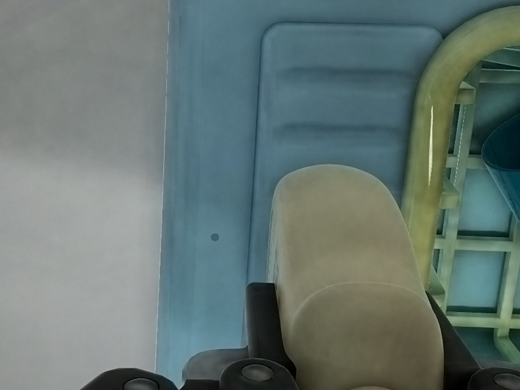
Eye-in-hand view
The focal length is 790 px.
Q: How far must the end effector travel sideways and vertically to aim directly at the yellow green dish rack at pixel <422, 195>?
a: left by 3.4 cm, up by 1.1 cm
b: right by 3.4 cm, up by 1.1 cm
A: b: right by 3.4 cm, up by 1.1 cm
Q: Range to the yellow green dish rack at pixel <422, 195>?
a: 22.4 cm
b: 11.9 cm
A: a: 22.4 cm
